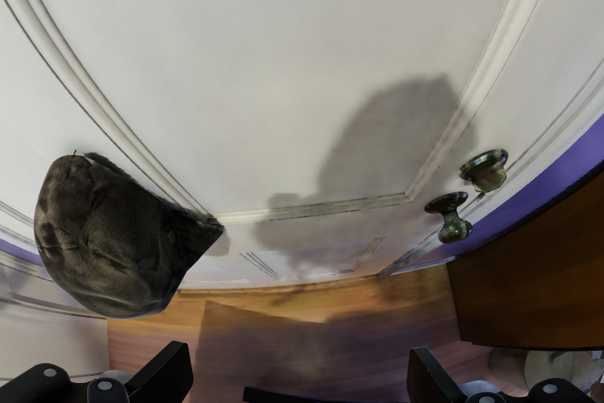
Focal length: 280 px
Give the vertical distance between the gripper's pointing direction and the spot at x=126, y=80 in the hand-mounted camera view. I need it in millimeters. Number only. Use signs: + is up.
137

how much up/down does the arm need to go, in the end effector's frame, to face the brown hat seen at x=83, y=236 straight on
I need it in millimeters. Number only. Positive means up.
35

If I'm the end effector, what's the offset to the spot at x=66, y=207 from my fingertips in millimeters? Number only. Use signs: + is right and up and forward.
-168, 56, 36

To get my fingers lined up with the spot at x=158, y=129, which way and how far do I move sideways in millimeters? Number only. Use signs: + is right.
-110

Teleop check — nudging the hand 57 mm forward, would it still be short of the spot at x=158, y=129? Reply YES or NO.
YES

